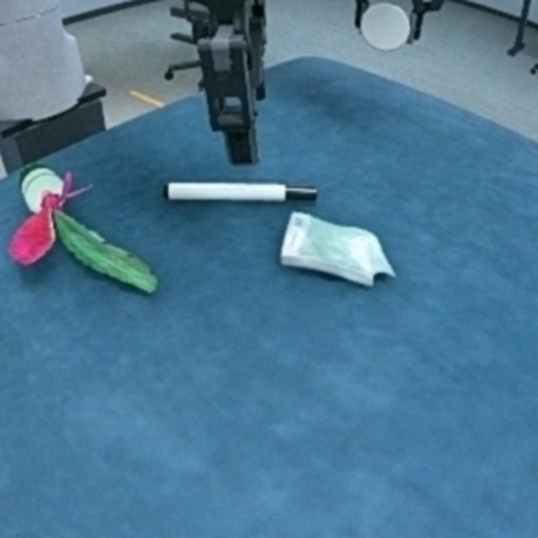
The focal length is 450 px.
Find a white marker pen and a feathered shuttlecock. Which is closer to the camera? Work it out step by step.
White marker pen: at (180, 189), depth ~ 41.6 cm
Feathered shuttlecock: at (116, 262), depth ~ 33.8 cm
Comparison: 33.8 < 41.6
Closer: feathered shuttlecock
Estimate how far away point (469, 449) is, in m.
0.226
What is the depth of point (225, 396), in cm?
26.8
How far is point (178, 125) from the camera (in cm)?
54.3
